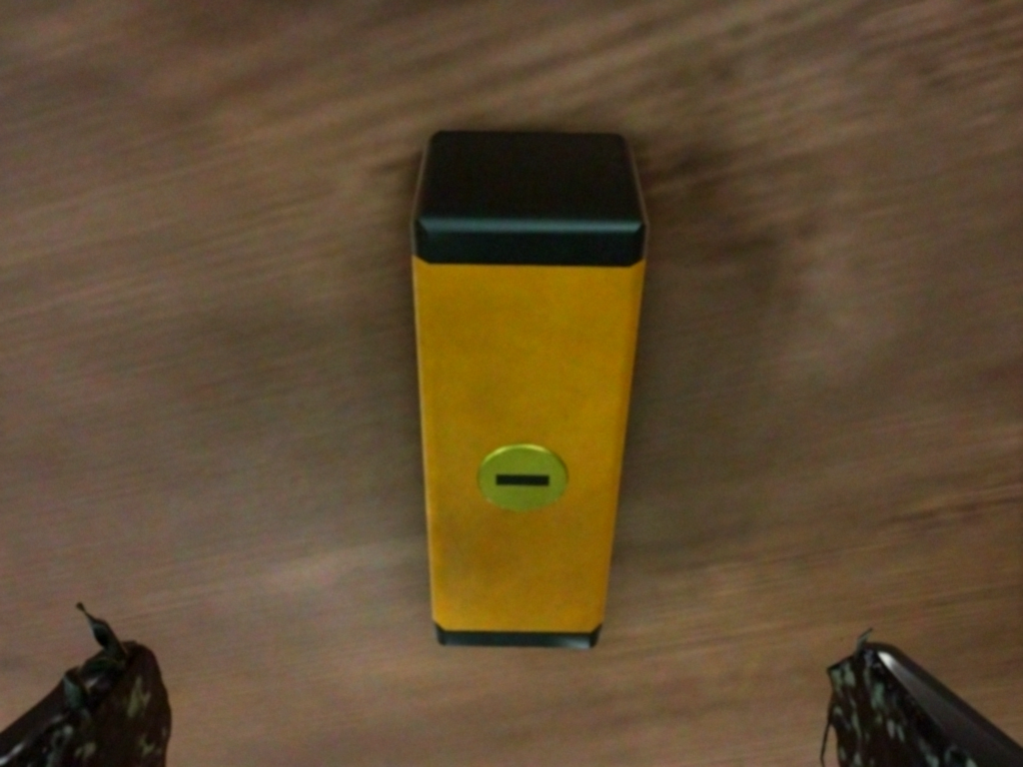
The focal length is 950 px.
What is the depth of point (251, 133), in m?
0.121
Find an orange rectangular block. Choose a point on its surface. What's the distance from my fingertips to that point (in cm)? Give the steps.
Where the fingertips would meet: at (508, 684), depth ≈ 10.3 cm
Orange rectangular block: at (510, 320), depth ≈ 10.9 cm
Forward = object depth - fingertip depth = 10.9 - 10.3 = 0.6 cm
Right of the fingertips ≈ 0.0 cm
Down from the fingertips ≈ -4.0 cm
Straight-line distance = √(forward² + right² + down²) = √(0.6² + 0.0² + (-4.0)²) = 4.0 cm
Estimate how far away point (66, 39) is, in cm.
11.4
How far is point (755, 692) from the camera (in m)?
0.196
